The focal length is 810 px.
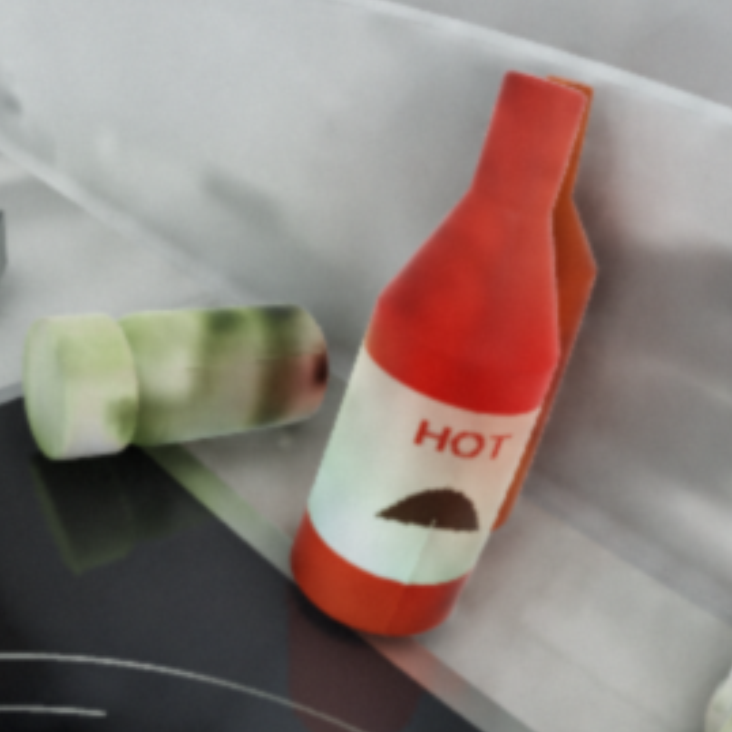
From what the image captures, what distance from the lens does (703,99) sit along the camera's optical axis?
162mm

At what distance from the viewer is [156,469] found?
18.1cm

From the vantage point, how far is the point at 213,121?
24.0cm

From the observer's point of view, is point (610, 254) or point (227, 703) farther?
point (610, 254)

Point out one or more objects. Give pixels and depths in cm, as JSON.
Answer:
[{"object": "pale green jar", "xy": [194, 368], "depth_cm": 17.3}, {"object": "red sauce bottle", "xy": [404, 483], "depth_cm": 13.8}]

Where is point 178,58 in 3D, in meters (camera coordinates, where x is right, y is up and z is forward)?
(-0.059, 0.098, 0.241)

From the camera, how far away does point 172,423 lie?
17.3 cm

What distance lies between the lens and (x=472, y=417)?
5.21 inches

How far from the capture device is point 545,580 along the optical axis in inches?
7.08

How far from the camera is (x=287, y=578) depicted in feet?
0.53

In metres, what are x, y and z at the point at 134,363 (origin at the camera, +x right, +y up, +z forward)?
(-0.049, 0.000, 0.167)

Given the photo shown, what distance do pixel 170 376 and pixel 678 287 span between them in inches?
4.31

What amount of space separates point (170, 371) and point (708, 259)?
0.378 ft

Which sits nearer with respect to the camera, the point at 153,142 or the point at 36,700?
the point at 36,700

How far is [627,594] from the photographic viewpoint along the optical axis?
0.18 meters

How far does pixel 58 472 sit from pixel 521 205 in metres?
0.12

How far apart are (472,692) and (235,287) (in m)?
0.16
